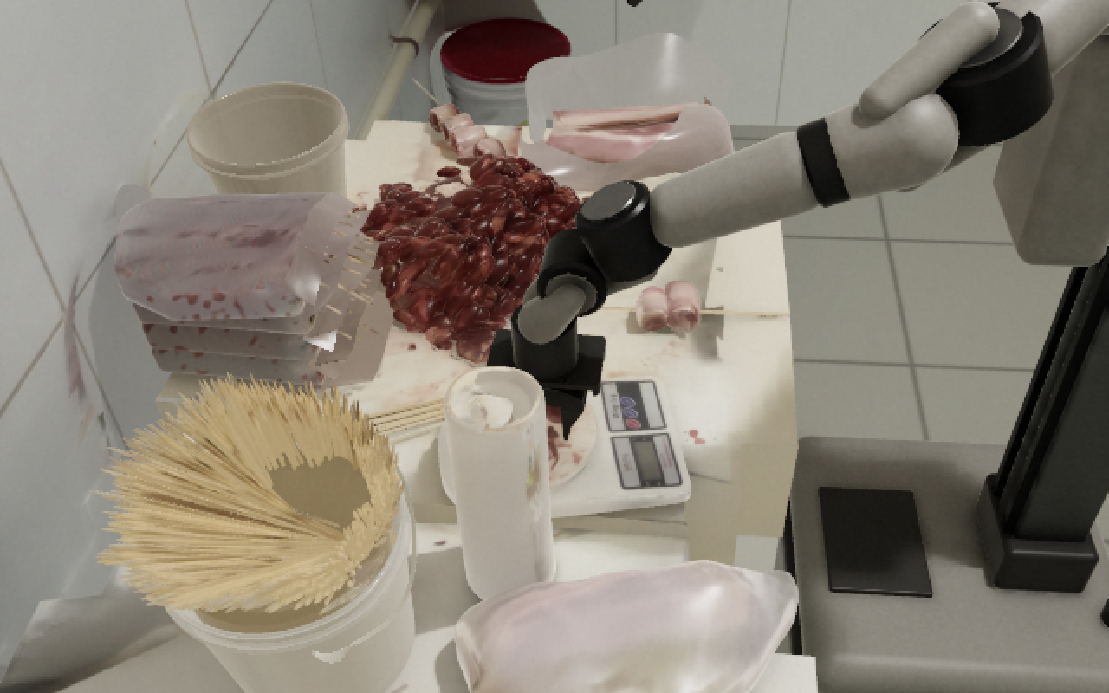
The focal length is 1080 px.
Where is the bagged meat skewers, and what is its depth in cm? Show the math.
Location: (297, 231)
Edges: (116, 250), (344, 260)
Size in the image = √((344 - 116)² + (260 - 250)²) = 228 px
Physical size ≈ 23.3 cm
Depth = focal length × physical size / size in the image = 1080 × 23.3 / 228 = 110.4 cm
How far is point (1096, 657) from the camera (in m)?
1.50
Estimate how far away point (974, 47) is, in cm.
73.8
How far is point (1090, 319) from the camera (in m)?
1.28
